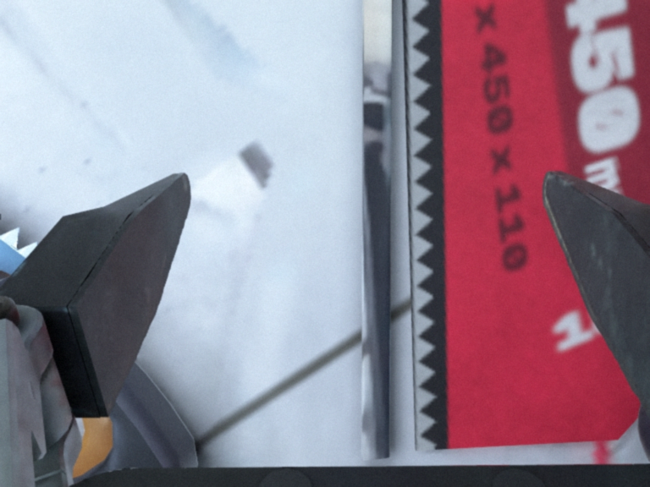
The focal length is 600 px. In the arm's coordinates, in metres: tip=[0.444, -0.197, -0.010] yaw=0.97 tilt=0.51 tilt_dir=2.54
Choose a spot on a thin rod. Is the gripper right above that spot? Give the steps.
Thin rod: at (379, 136)
Going straight down, the gripper lands at: (358, 193)
Gap right in the picture ~ 0.007 m
Gap up in the picture ~ 0.018 m
Picture right, in the arm's axes = (cos(yaw), sin(yaw)) = (cos(0.97), sin(0.97)) = (0.565, 0.825)
Picture up, in the arm's axes = (-sin(yaw), cos(yaw)) = (-0.825, 0.565)
Move = gap right * picture right + gap up * picture up = 0.007 * (0.565, 0.825) + 0.018 * (-0.825, 0.565) = (-0.011, 0.016) m
Goal = tip + move = (0.444, -0.197) + (-0.011, 0.016) = (0.433, -0.181) m
Length of the move = sqrt((-0.011)**2 + 0.016**2) = 0.019 m
Lined up (within 0.02 m)? 0.019 < 0.02, so yes
